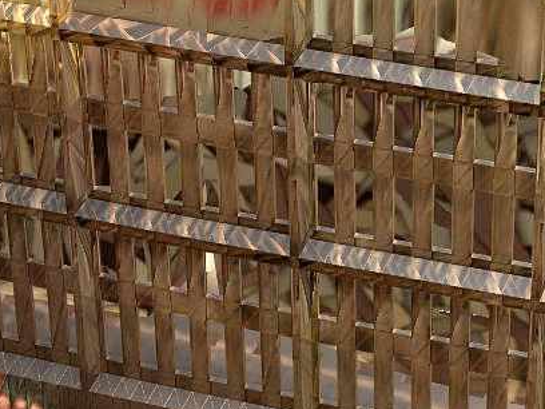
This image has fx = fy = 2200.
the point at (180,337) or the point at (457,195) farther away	The point at (180,337)
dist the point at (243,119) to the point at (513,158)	108 mm
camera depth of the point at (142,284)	805 mm
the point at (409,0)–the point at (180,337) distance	206 mm
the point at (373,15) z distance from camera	710 mm
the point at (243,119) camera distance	780 mm
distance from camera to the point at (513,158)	720 mm
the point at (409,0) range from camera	708 mm
